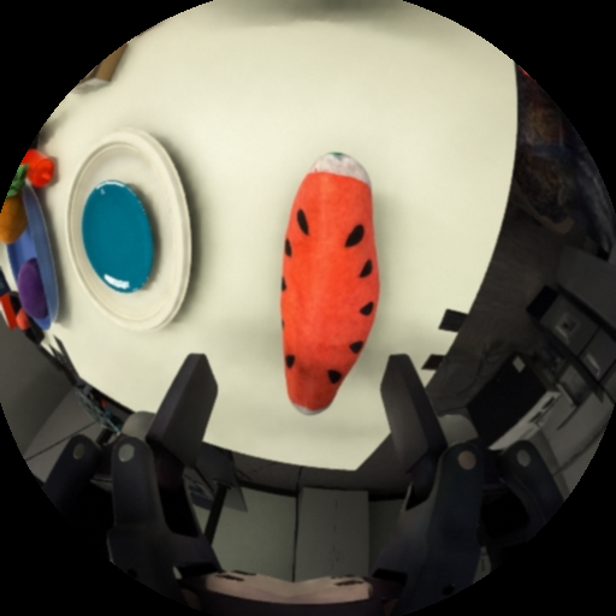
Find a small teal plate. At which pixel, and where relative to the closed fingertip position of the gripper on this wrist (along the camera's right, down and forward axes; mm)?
(120, 209), offset (-142, -98, 34)

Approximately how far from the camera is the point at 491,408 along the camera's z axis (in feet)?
3.550

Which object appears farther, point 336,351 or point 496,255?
point 496,255

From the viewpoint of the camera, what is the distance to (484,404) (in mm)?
1162

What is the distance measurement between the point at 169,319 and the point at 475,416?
6.233 feet

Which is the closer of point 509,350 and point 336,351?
point 336,351

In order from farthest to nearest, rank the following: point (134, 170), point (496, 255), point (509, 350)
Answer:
1. point (509, 350)
2. point (496, 255)
3. point (134, 170)

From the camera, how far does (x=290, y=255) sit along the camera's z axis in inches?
4.08

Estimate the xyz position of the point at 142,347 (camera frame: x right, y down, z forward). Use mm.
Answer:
(-184, 44, 197)

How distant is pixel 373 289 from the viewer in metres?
0.109

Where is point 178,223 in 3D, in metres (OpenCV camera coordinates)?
(-0.079, -0.052, 0.112)

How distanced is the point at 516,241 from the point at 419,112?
1216 mm

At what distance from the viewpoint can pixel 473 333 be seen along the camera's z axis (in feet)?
3.335

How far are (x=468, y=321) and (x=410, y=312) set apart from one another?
1159 millimetres

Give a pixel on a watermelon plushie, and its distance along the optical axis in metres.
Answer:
(342, 304), 0.103 metres

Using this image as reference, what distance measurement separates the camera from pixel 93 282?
5.92 inches

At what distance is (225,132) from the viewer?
0.100 m

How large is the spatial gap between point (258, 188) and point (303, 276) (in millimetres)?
67

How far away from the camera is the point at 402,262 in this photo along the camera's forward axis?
0.132 m
